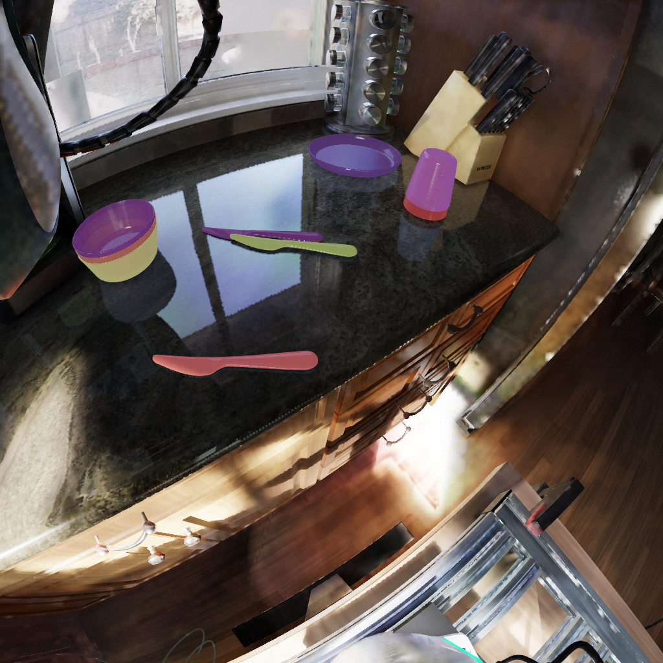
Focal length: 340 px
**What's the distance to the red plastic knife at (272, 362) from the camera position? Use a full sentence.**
Relative to the camera, the red plastic knife at (272, 362) sits at a depth of 0.33 m.

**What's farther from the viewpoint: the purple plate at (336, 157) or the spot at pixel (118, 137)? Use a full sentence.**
Comparing how far the purple plate at (336, 157) and the spot at pixel (118, 137) are from the camera, the farther is the purple plate at (336, 157).

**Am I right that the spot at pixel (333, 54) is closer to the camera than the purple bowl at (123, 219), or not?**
No.

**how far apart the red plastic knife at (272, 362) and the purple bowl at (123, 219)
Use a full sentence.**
The red plastic knife at (272, 362) and the purple bowl at (123, 219) are 0.32 m apart.

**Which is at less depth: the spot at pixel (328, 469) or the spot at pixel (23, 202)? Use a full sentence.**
In the comparison between the spot at pixel (328, 469) and the spot at pixel (23, 202), the closer to the camera is the spot at pixel (23, 202).

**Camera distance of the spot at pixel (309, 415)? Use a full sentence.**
The distance from the camera to the spot at pixel (309, 415) comes out to 0.44 m.

